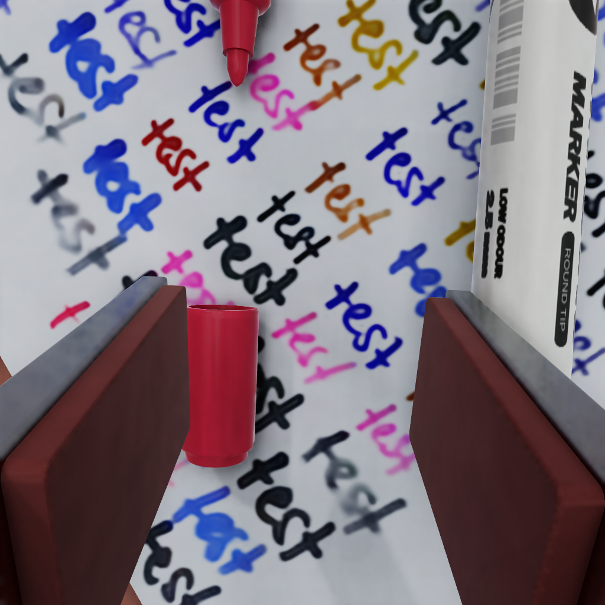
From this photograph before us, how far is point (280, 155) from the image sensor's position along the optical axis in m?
0.119

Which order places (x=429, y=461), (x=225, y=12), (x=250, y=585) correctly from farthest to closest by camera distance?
(x=250, y=585) > (x=225, y=12) > (x=429, y=461)

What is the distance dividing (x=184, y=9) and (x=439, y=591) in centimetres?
15.0

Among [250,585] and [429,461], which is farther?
[250,585]

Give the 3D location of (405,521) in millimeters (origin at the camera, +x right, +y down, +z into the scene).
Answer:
(25, 53, 125)

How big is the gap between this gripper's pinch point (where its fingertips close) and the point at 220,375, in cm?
3.3

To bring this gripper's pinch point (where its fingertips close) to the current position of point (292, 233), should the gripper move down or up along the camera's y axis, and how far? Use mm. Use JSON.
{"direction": "up", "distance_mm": 25}

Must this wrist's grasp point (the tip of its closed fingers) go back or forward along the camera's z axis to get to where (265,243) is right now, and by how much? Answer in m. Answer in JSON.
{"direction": "forward", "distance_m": 0.043}

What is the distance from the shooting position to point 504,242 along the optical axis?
0.261 ft

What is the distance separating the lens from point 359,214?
0.120 m

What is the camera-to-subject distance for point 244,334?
0.351 feet

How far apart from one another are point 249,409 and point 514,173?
68mm

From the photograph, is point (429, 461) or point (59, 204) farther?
point (59, 204)

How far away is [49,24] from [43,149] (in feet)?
0.092

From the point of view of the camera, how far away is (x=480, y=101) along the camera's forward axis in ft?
0.388

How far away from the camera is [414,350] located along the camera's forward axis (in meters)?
0.122

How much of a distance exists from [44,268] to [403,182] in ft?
0.282

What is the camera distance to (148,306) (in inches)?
2.50

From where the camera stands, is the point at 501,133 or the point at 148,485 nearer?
the point at 148,485

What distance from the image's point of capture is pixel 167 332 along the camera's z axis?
2.50 inches

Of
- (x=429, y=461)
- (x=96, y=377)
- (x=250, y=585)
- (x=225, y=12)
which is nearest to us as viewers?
(x=96, y=377)

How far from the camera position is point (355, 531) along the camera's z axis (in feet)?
0.410

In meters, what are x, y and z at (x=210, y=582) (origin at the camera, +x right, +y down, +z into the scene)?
(-0.022, 0.068, 0.126)

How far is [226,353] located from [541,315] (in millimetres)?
59

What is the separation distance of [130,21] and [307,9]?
1.58 inches

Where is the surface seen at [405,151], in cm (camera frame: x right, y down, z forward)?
(2.4, -3.5, 11.9)

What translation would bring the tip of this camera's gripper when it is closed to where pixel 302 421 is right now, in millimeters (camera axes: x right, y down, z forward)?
(0, 19, 46)
